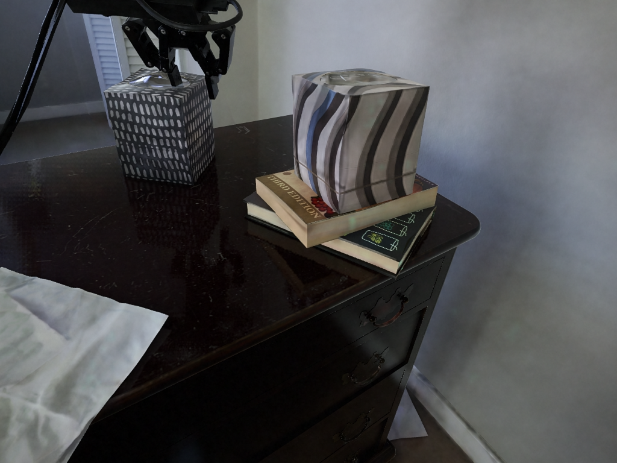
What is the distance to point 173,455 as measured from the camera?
440 mm

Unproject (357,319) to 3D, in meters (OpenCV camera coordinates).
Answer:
(0.063, 0.114, 0.511)

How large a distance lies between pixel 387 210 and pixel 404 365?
0.357m

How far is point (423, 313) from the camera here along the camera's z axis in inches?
25.18

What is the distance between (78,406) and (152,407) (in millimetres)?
75

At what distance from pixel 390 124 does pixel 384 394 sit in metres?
0.527

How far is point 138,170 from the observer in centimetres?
58.7

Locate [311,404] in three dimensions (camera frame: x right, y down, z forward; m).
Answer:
(0.005, 0.257, 0.584)

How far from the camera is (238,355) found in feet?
1.316

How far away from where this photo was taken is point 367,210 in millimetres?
468

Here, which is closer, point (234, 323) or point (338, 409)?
point (234, 323)

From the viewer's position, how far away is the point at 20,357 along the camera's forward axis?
0.338m

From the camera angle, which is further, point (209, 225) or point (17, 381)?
point (209, 225)

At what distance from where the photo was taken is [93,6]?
0.381m

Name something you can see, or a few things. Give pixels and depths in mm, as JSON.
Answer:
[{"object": "tan paperback book", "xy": [287, 201], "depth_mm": 464}, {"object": "box", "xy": [153, 139], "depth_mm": 552}, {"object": "black book", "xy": [391, 245], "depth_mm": 453}, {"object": "dresser drawer", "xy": [360, 418], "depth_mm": 725}]

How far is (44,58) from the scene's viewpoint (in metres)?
0.345

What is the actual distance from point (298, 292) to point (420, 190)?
8.28 inches
